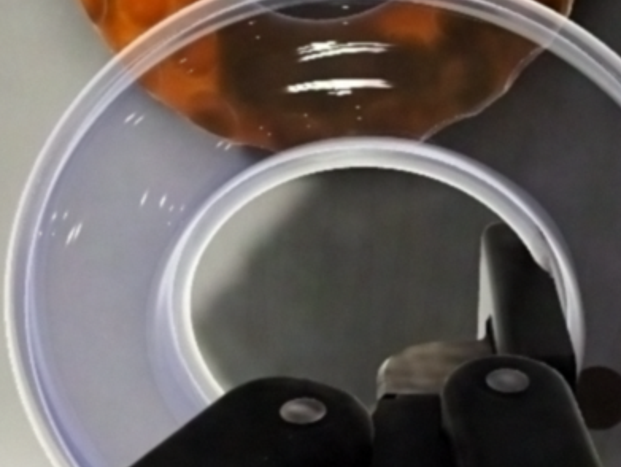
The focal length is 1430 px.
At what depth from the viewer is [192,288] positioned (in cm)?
24.9

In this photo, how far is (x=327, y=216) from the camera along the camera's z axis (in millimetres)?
243

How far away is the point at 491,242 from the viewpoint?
16.4cm

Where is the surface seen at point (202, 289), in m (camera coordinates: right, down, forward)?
(-0.019, 0.010, 0.249)

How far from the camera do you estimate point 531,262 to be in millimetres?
157

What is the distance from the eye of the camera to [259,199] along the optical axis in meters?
0.245

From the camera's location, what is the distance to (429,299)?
23.9 cm

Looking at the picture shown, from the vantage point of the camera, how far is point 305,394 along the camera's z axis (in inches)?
4.98

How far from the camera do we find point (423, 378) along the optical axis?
0.141m

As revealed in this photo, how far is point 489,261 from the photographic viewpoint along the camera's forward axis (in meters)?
0.160
